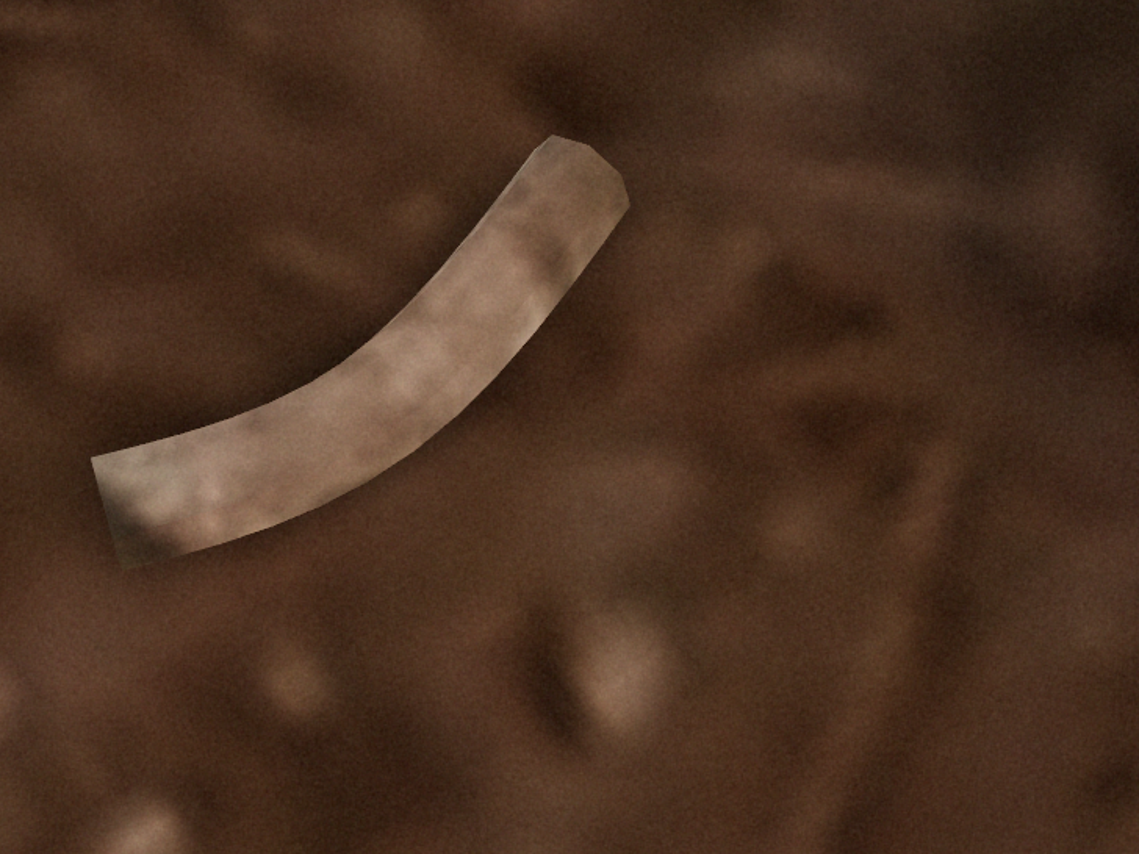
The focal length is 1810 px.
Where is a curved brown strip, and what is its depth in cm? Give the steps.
Location: (337, 421)
Edge pixels: (115, 550), (627, 192)
Size in the image = √((627 − 115)² + (550 − 192)²) = 625 px
Actual size ≈ 7.5 cm
Distance = focal length × actual size ÷ size in the image = 1810 × 7.5 ÷ 625 = 21.7 cm
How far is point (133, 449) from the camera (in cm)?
20.0
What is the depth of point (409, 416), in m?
0.205
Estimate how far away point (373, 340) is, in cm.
20.8
